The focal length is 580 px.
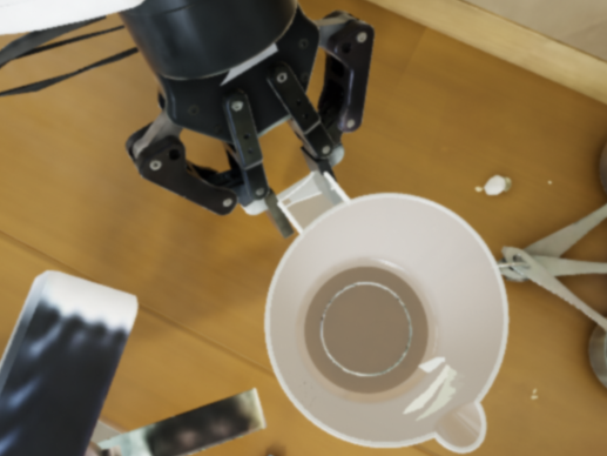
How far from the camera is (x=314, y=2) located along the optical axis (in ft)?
1.599

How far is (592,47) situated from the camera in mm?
421

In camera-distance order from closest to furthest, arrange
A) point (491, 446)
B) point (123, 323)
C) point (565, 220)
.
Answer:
point (123, 323), point (491, 446), point (565, 220)

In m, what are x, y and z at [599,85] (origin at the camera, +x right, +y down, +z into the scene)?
(0.230, -0.111, 0.447)

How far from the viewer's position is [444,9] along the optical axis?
45.3cm

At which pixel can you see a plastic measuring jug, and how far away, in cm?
[415, 357], 41.8 cm

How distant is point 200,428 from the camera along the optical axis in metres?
0.320

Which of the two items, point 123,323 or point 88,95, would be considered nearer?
point 123,323

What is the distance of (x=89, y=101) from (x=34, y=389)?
337 mm

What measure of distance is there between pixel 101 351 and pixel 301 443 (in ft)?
0.825

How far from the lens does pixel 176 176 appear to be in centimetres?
28.0

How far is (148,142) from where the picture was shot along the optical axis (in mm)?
275

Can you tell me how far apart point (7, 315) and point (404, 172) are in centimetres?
31.7

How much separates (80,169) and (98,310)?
0.966ft

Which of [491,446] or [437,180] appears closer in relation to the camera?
[491,446]

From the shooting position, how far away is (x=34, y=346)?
0.183 metres

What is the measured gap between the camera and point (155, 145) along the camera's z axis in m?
0.272

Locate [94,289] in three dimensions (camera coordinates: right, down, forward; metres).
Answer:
(-0.070, 0.020, 0.195)
